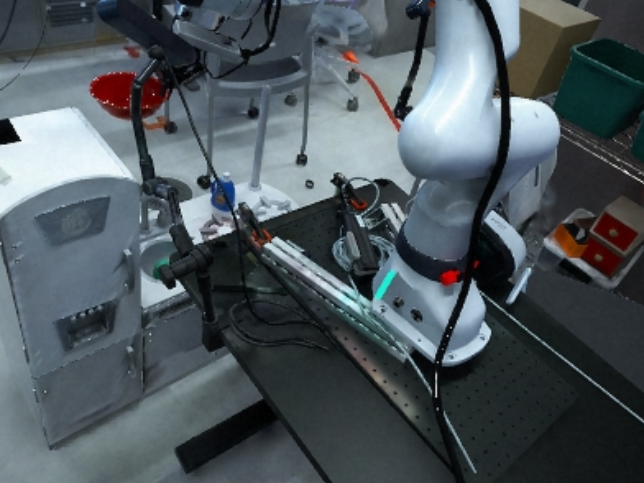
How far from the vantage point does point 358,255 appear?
3.451ft

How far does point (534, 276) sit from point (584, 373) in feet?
1.869

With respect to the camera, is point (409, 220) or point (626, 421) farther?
point (626, 421)

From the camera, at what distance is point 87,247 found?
3.540 ft

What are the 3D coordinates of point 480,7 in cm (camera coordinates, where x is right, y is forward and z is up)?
(19.9, 68.0, 29.5)

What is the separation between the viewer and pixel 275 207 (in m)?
1.662

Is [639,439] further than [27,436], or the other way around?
[27,436]

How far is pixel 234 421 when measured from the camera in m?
1.542

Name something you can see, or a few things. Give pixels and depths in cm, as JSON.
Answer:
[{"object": "toy freezer door", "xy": [79, 403], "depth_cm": 139.9}, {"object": "toy fridge door", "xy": [51, 245], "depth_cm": 101.6}, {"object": "toy cupboard door", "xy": [183, 339], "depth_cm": 152.8}]

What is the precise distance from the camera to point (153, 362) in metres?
1.502

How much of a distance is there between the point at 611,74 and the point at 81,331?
5.287ft

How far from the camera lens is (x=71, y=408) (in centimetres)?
138.9

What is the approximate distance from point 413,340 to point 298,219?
0.391 meters

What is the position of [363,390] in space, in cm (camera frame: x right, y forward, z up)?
(6.8, 91.4, -24.2)

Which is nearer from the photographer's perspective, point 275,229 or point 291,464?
point 275,229

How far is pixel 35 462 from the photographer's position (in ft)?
4.716

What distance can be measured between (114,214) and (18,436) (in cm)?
79.9

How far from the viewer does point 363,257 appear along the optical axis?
3.453 feet
